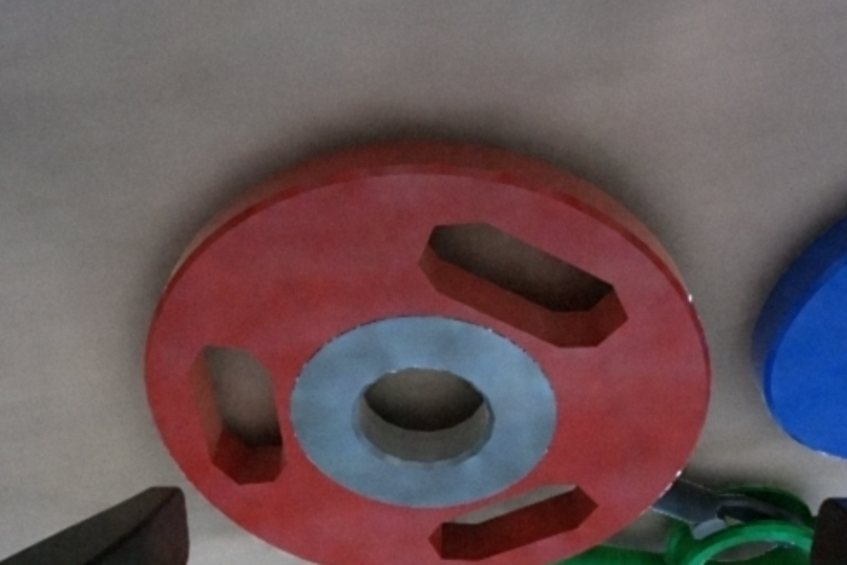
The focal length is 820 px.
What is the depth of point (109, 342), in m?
0.146
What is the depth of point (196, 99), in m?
0.117
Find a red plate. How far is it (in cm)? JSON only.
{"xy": [349, 264], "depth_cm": 12.2}
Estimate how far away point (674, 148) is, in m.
0.124
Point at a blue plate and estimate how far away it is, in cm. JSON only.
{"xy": [830, 359], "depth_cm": 14.1}
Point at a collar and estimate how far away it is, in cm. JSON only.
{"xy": [766, 508], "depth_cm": 17.2}
